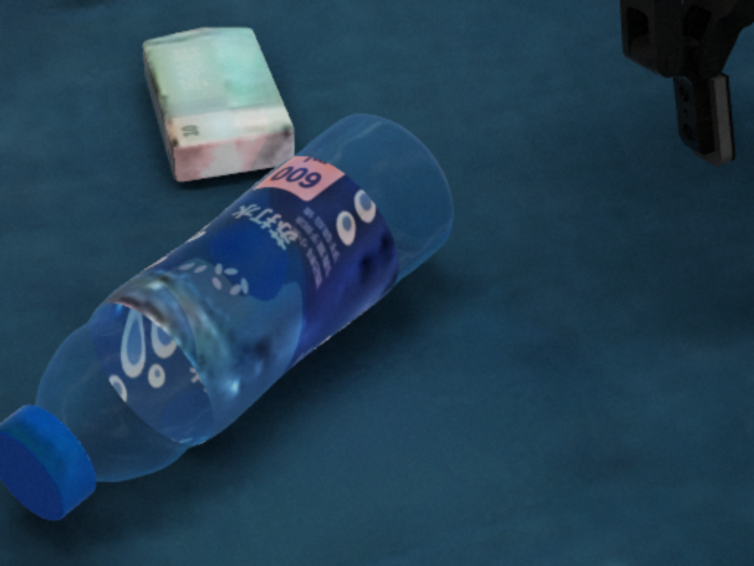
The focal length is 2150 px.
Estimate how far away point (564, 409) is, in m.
0.853
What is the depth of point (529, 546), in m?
0.805
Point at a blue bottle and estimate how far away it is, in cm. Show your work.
Pixel: (34, 465)
Opposite edges: (6, 419), (76, 505)
Apparent size = √((76 − 6)² + (505 − 419)²) = 111 px
Actual size ≈ 4.0 cm
Depth = focal length × actual size ÷ apparent size = 2150 × 4.0 ÷ 111 = 77.5 cm
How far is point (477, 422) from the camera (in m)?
0.848
